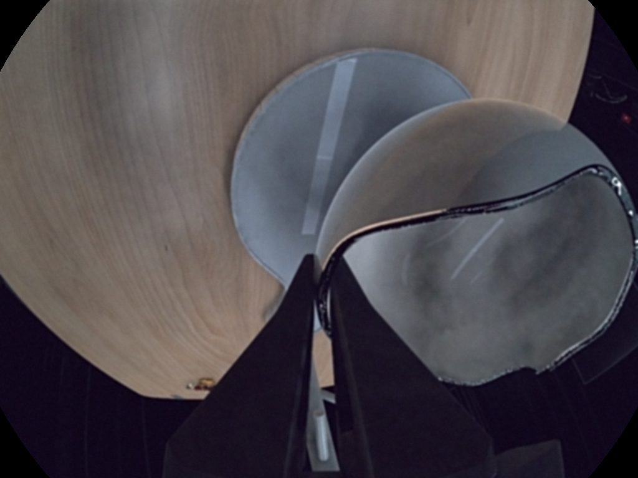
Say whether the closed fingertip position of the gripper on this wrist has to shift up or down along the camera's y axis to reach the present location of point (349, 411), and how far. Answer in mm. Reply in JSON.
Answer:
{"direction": "down", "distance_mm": 46}

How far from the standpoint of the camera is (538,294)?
10.0 cm

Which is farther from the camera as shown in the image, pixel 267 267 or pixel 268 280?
pixel 268 280

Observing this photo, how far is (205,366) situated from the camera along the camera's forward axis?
0.292 metres

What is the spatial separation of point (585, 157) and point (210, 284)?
0.212 m

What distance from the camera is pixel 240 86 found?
0.313 ft

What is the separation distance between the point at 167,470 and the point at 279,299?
18.9cm

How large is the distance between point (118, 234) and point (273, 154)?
11.9cm

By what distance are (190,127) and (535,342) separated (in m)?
0.206

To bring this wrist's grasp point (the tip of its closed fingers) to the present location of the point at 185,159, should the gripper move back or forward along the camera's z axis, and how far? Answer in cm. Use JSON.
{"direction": "forward", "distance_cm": 1.8}

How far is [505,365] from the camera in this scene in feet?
0.313

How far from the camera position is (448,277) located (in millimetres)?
144

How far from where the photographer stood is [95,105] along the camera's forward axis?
7.5 centimetres

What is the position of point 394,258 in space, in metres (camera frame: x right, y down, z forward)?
(0.045, 0.012, 0.143)

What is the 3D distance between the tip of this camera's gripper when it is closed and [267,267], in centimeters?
7.4

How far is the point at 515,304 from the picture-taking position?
112 millimetres

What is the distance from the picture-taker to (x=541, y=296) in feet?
0.317

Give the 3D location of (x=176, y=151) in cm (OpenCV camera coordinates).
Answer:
(-7.3, -4.5, 10.7)

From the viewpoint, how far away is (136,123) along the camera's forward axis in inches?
3.55

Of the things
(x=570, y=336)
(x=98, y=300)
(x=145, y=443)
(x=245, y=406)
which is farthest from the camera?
(x=145, y=443)

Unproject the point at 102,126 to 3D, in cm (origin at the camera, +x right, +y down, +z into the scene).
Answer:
(-11.1, -5.7, 8.3)

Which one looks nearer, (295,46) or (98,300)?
(295,46)

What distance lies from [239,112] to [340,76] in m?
0.050

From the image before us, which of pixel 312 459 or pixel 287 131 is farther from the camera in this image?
pixel 312 459

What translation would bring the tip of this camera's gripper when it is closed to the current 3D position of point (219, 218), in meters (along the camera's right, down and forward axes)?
(-0.062, -0.021, 0.048)

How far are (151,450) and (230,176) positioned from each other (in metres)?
1.507

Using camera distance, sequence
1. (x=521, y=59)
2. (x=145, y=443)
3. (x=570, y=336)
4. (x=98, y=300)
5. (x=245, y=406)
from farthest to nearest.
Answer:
(x=145, y=443) > (x=98, y=300) > (x=521, y=59) > (x=570, y=336) > (x=245, y=406)
